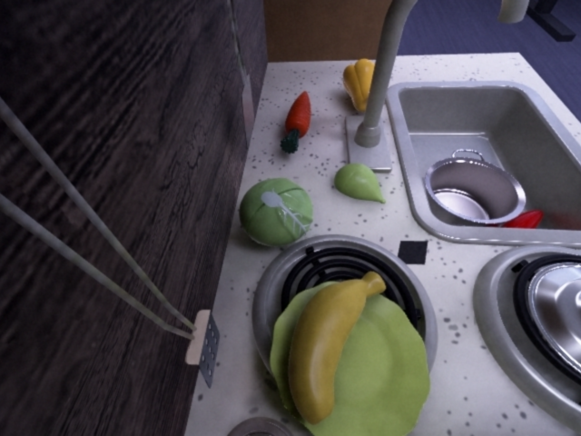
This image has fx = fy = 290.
Along the camera's viewing axis, the spot at 51,93 is 78 mm out.
The Euclidean distance from the carrot near 303,111 to the green cabbage near 284,211 measures 169 mm.
Measured in 3D, the distance from the yellow banana near 311,399 to the spatula near 244,103 is 211 mm.
A straight line from the spot at 178,126 to the green pear near 350,182 would be 185 mm long.
For the carrot near 303,111 versus the green cabbage near 284,211, closer to the camera is the green cabbage.
The range from the camera to the spatula near 244,103 is 236 mm.
Between the green pear near 350,182 and the spot at 183,59, the greater distance from the camera belongs to the green pear near 350,182.
From the look of it, the yellow banana near 311,399 is 157 mm from the camera.
